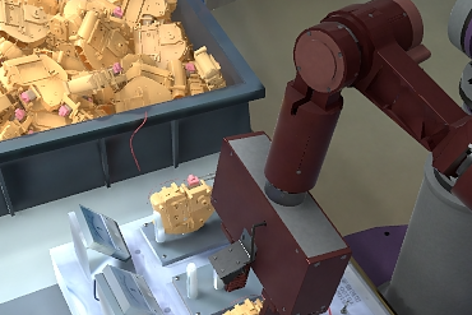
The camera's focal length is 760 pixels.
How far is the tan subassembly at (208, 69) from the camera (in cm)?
111.3
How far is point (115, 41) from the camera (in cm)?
110.6
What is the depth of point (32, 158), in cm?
101.0
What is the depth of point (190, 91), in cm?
113.0
